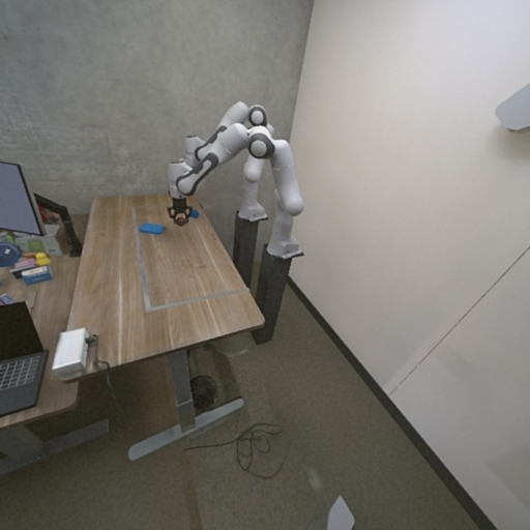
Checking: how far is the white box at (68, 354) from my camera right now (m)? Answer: 0.746 m.
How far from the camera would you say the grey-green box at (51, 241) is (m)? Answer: 1.314 m.
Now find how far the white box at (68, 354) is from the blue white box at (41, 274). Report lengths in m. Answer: 0.705 m.
